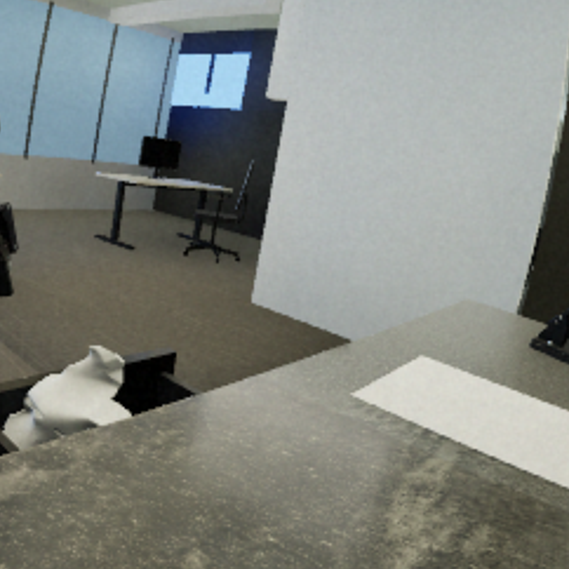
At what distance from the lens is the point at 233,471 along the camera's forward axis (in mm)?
369

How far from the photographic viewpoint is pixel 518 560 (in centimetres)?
31.0

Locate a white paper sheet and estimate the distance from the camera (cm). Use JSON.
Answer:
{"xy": [483, 424], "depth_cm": 52.8}

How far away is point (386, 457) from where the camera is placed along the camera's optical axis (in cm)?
43.2

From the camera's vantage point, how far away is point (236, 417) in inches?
17.85

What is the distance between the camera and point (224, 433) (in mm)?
421

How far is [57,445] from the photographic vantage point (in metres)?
0.347

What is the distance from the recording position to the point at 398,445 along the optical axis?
1.498 ft

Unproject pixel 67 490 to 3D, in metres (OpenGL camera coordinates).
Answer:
(-0.138, -0.132, -0.301)

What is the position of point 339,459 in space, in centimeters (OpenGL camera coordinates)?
(4.6, -14.2, -41.5)

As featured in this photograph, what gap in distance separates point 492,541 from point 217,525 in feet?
0.645

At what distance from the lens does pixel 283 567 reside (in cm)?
27.7
